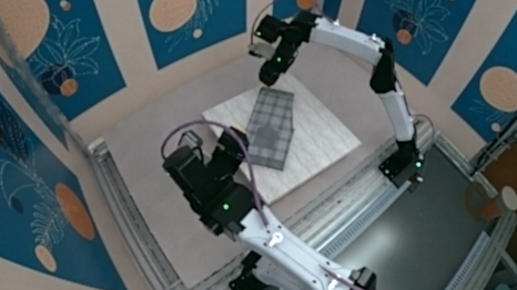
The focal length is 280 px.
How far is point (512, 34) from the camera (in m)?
0.578
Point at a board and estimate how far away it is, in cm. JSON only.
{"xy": [310, 141], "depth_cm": 83.5}
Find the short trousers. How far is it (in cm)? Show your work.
Position in the image: (273, 122)
Edge pixels: (248, 121), (292, 134)
Span in the image = sqrt((292 - 248)**2 + (134 - 121)**2) = 46 px
Physical span ~ 14.2 cm
Depth = focal length * physical span / span in the image = 280 * 14.2 / 46 = 86.4 cm
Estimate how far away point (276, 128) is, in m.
0.837
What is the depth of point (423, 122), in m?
1.082
